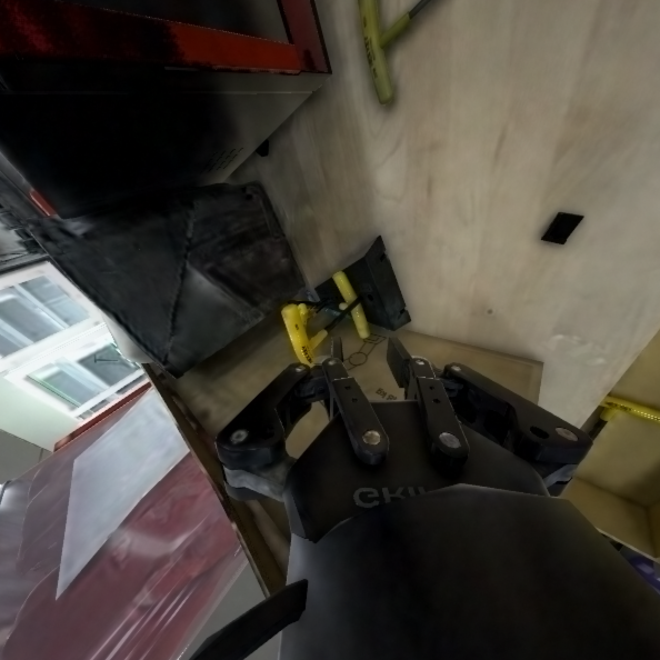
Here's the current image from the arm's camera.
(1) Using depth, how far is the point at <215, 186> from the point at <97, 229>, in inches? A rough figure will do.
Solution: 7 inches
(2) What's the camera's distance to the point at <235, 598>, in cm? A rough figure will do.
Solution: 67 centimeters
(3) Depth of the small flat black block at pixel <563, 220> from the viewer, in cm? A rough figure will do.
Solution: 19 centimeters
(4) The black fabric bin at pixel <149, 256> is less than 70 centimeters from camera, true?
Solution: Yes
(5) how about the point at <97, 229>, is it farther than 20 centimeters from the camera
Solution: Yes
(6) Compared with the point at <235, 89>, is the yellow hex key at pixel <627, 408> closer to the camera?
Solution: No
